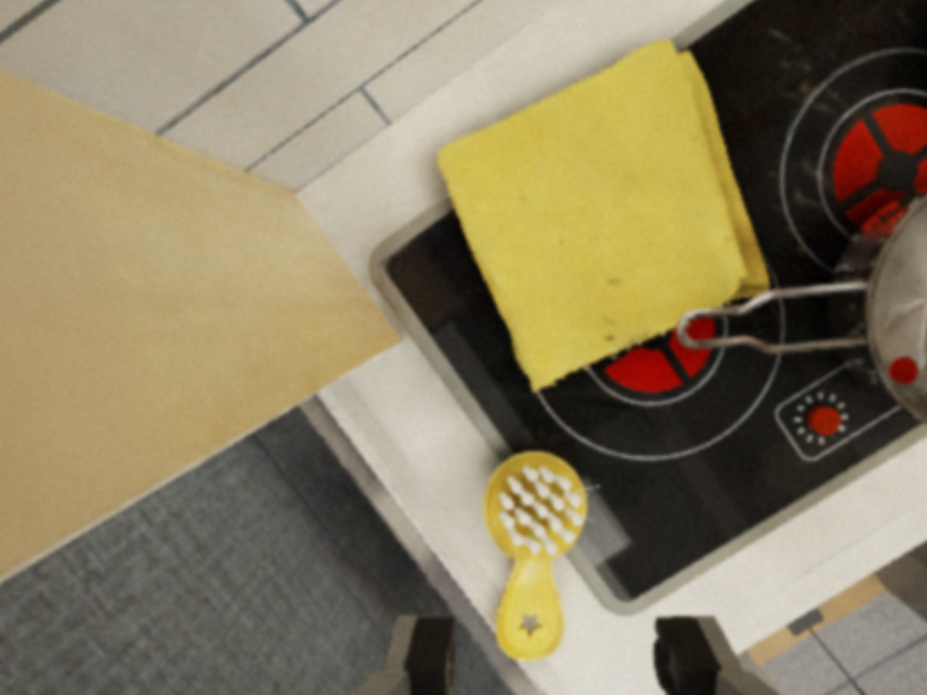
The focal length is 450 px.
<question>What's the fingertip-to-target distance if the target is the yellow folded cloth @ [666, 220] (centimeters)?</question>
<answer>About 14.3 cm</answer>
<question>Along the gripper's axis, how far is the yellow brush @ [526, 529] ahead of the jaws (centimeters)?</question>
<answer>About 5.5 cm</answer>
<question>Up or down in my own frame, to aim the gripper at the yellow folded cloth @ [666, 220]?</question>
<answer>Up</answer>
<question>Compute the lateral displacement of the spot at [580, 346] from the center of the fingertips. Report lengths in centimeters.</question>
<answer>1.6 cm right</answer>
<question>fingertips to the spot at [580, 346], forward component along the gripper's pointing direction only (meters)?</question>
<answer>About 0.072 m</answer>
